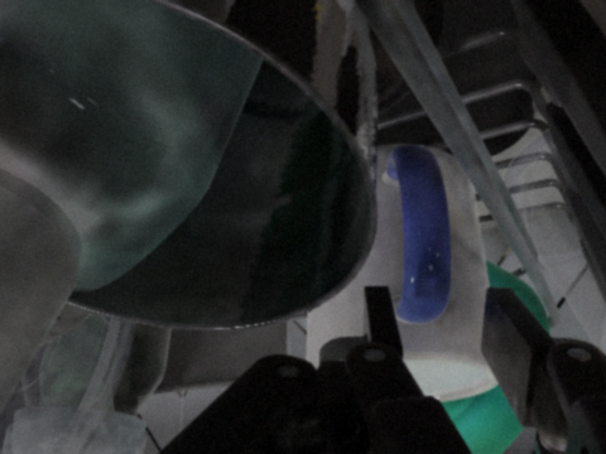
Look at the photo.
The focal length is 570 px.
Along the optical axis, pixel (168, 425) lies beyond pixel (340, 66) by 563 mm.
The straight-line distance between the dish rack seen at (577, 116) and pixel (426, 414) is 74 mm.
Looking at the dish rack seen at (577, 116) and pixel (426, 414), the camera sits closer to pixel (426, 414).
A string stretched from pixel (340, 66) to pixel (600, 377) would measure 85 mm.
